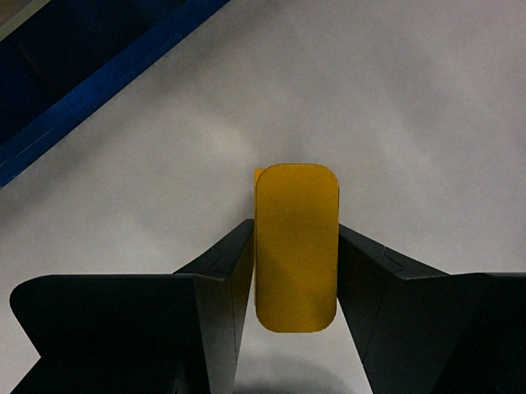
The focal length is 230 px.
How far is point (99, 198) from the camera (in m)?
0.152
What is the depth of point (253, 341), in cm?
16.1
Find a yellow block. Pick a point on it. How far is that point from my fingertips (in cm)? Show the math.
Where the fingertips would meet: at (283, 229), depth: about 11.1 cm
Yellow block: at (282, 260), depth: about 8.2 cm
Forward = object depth - fingertip depth = 8.2 - 11.1 = -2.9 cm
Right of the fingertips: about -0.3 cm
Down from the fingertips: about 0.9 cm
Distance = sqrt(forward^2 + right^2 + down^2) = sqrt((-2.9)^2 + (-0.3)^2 + 0.9^2) = 3.1 cm
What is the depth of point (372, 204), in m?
0.159
